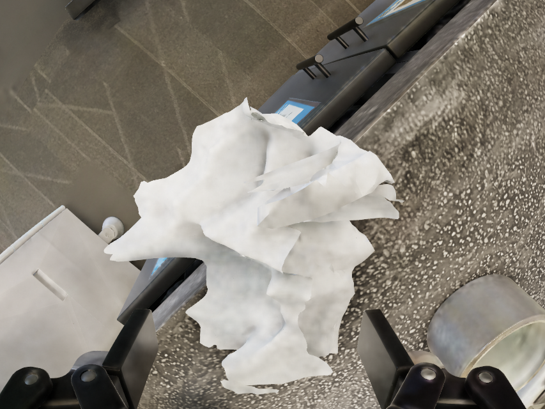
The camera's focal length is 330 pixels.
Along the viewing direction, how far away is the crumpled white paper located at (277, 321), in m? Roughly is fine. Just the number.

0.16

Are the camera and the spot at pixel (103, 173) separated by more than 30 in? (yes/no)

Yes.

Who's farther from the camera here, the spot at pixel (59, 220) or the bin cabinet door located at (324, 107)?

spot at pixel (59, 220)

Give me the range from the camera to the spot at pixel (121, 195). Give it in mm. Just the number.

1023

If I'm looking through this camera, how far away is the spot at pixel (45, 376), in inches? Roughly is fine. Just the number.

3

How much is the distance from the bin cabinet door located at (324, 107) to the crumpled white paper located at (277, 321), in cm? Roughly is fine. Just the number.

23

